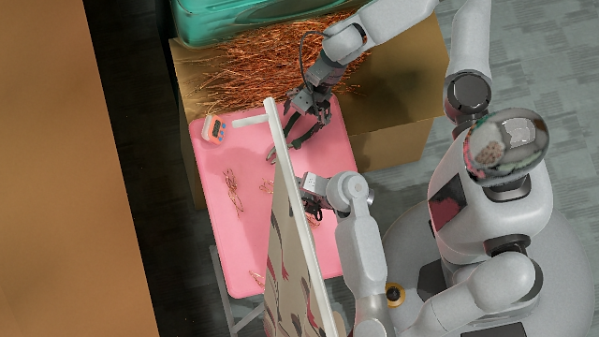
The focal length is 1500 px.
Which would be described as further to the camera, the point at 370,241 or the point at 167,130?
the point at 167,130

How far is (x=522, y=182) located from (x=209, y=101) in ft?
3.22

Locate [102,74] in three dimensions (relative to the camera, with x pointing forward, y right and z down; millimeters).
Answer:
(4543, -597, -285)

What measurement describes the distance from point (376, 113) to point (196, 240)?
0.78 meters

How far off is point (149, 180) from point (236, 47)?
2.328ft

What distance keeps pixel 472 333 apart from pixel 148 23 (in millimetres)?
1410

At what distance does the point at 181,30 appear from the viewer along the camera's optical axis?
384.1cm

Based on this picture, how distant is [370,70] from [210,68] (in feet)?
1.37

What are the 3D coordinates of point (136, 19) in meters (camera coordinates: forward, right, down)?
(4.616, -0.503, -0.460)

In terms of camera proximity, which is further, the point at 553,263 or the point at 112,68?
the point at 112,68

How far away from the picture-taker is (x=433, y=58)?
394.5 centimetres

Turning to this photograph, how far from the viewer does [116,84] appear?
4533 mm

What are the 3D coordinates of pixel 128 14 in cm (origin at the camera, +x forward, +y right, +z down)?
(462.1, -52.7, -47.5)

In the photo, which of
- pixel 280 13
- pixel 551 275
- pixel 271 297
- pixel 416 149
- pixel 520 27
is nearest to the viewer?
pixel 271 297

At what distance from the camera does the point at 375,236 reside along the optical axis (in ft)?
11.17

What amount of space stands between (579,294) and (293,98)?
3.432 feet

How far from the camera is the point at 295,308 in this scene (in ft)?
9.34

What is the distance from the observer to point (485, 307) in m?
3.26

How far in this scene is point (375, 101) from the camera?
12.771 ft

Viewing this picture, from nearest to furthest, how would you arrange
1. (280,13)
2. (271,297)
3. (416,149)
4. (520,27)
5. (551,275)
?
(271,297), (280,13), (551,275), (416,149), (520,27)

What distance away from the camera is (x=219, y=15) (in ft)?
12.27

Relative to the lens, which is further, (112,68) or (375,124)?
(112,68)

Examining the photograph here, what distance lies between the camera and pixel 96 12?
461.7 centimetres
